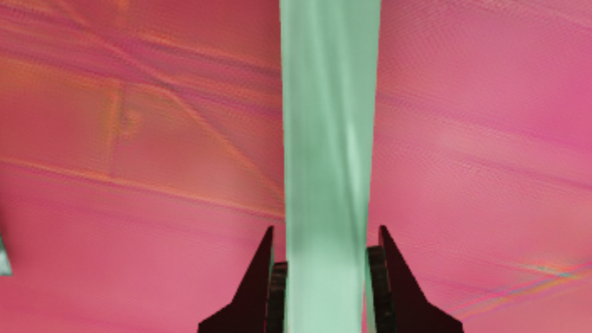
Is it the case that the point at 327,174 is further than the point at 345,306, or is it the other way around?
the point at 345,306

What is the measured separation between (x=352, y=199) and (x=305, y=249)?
0.017 meters

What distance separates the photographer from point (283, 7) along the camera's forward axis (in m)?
0.126

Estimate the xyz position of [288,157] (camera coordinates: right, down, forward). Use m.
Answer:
(-0.001, -0.002, 0.145)

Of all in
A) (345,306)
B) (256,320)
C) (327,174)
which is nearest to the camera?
(256,320)

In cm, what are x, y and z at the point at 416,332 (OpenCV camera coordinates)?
(2.0, 2.7, 12.4)

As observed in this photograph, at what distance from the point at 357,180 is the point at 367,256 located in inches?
0.60

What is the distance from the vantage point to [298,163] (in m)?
0.146

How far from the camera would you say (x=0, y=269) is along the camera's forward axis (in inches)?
7.96

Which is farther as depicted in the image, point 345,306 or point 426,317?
point 345,306

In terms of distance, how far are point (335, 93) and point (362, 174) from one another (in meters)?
0.019

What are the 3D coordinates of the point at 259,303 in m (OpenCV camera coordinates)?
(-0.006, 0.024, 0.131)

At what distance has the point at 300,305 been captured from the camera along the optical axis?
0.169 meters

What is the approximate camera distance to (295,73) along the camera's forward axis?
134mm

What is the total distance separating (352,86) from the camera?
0.135m

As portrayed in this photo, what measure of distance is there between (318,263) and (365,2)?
6.0 cm

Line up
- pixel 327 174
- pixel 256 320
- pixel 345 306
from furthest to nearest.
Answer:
pixel 345 306
pixel 327 174
pixel 256 320

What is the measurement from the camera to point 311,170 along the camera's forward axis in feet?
0.481

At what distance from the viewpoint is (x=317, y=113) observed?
13.9 cm

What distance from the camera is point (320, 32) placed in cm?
12.9
